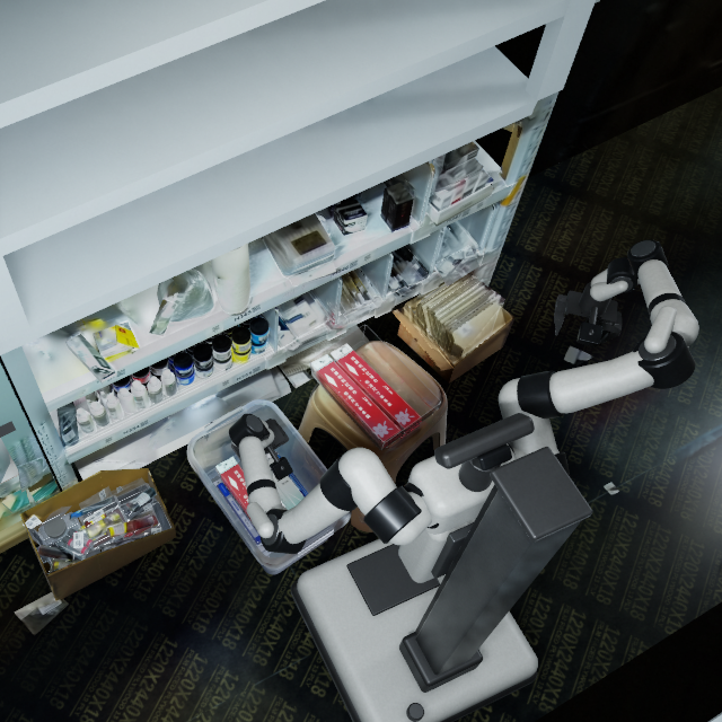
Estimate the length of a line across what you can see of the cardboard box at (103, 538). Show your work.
Physical size ≈ 28.0 cm
Opposite edges: (75, 485), (120, 568)
Apparent size = sqrt((120 - 75)^2 + (568 - 485)^2) = 94 px
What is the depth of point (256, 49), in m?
2.002
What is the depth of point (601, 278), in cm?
192.9
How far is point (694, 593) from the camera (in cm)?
261.9
